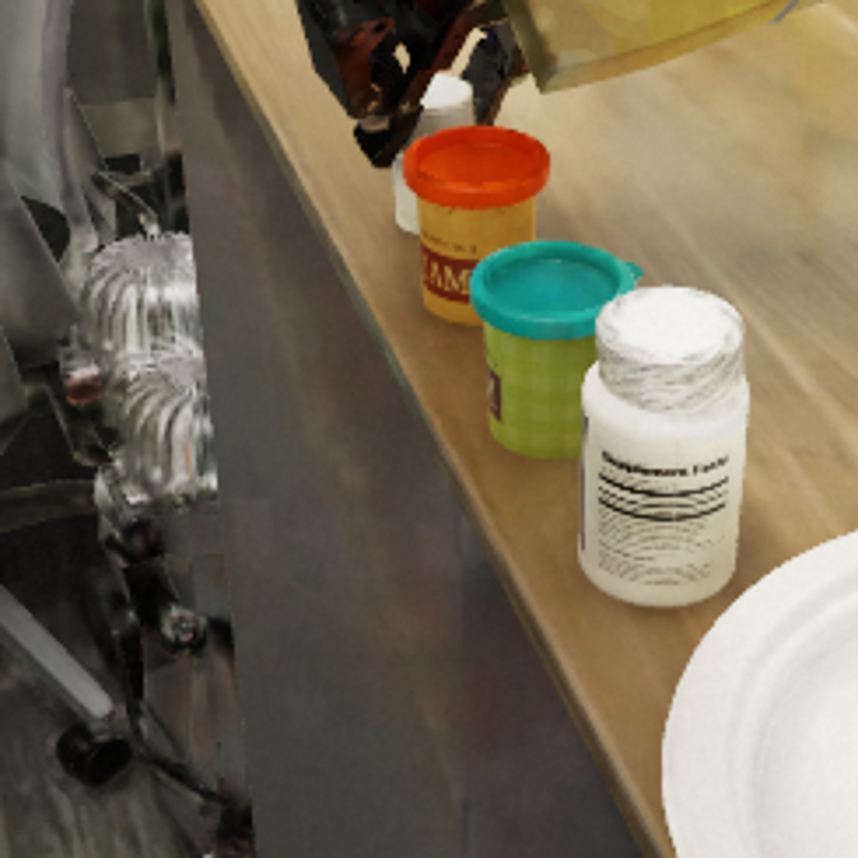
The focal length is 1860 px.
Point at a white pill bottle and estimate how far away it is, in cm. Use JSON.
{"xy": [688, 537], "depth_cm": 51.3}
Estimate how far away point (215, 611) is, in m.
1.60
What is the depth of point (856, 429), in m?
0.60
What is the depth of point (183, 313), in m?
1.62
